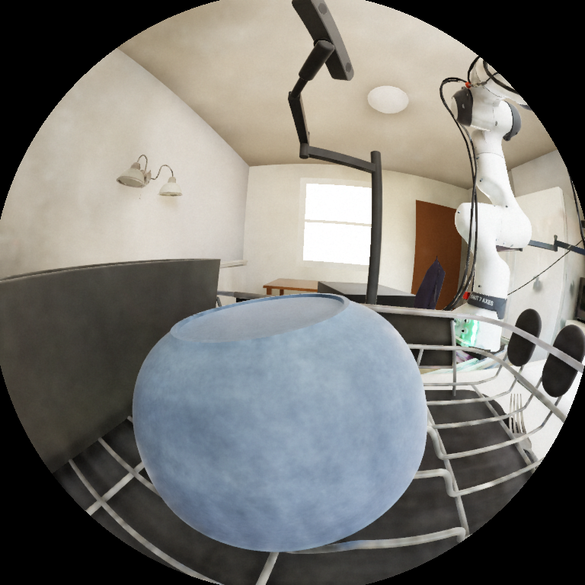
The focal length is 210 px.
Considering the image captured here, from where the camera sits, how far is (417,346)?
16.9cm

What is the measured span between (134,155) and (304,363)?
159.1 centimetres

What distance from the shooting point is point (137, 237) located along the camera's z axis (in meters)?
1.082

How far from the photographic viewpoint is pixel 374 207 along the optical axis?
0.507 m

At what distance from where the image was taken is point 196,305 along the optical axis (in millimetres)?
177

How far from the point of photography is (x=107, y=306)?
0.085m

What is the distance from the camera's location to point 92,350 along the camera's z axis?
0.075 m

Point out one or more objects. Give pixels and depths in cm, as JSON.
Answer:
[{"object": "blue bowl", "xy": [268, 426], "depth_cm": 4.1}]

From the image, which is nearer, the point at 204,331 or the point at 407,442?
the point at 407,442

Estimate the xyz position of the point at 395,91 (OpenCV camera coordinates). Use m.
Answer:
(0.760, -1.483, 0.870)

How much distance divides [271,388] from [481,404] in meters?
0.253

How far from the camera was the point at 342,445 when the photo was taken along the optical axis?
4.0 cm

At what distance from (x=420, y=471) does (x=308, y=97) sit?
79.25 inches

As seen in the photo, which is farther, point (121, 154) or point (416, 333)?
point (121, 154)

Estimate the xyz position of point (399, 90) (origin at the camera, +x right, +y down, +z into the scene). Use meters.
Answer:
(0.790, -1.492, 0.856)

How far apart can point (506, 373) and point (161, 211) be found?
1.892 meters

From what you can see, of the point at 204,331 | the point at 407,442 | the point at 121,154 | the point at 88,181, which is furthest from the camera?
the point at 121,154

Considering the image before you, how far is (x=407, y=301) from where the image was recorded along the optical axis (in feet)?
3.069
